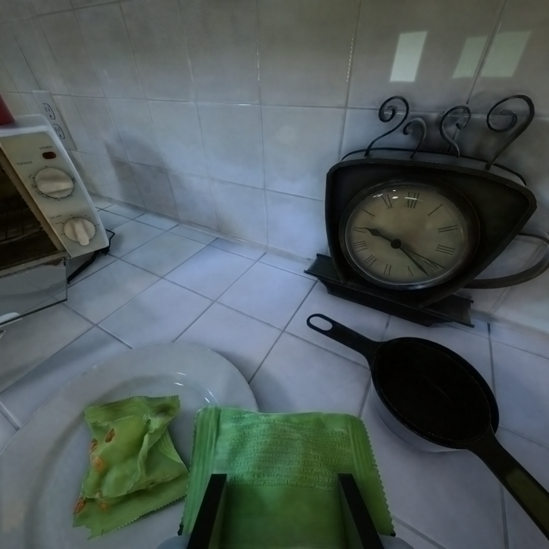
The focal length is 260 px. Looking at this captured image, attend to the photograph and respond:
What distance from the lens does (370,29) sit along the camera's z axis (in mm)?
239

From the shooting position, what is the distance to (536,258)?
27.2 cm

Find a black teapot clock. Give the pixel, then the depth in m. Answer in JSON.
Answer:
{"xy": [436, 208], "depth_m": 0.243}

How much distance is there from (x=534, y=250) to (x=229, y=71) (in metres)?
0.410

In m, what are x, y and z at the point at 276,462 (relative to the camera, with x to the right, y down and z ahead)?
(0.001, 0.090, 0.122)

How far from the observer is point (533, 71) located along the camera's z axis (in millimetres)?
205

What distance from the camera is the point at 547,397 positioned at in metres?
0.255

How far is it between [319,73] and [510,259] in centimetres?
29.5

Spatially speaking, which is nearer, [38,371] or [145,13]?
[38,371]

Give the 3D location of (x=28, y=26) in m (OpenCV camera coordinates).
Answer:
(-0.442, -0.446, 0.459)

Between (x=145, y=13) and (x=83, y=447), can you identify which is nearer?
(x=83, y=447)

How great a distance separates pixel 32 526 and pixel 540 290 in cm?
50.8

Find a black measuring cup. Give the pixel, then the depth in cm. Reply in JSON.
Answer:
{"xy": [368, 348], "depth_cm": 25.0}

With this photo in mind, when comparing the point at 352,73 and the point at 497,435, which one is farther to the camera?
the point at 352,73

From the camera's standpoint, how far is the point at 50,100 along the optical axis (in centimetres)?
54.0

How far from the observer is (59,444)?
219 millimetres

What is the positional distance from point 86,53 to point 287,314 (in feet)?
1.791

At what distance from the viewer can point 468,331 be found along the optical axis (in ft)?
1.050

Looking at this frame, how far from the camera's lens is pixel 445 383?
24.8 cm
